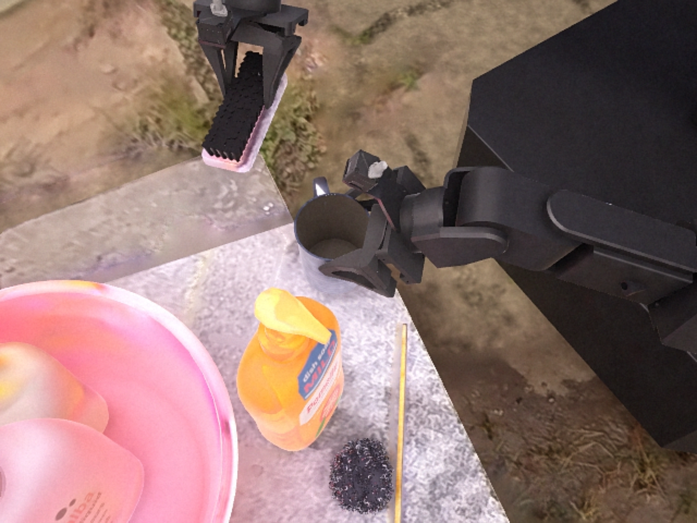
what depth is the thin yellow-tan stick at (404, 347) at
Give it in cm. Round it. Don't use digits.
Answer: Seventy-one centimetres
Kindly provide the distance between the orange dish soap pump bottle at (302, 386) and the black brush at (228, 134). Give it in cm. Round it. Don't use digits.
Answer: Twenty-nine centimetres
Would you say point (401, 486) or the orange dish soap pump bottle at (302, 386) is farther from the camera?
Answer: Point (401, 486)
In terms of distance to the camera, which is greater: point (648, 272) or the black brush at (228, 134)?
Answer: The black brush at (228, 134)
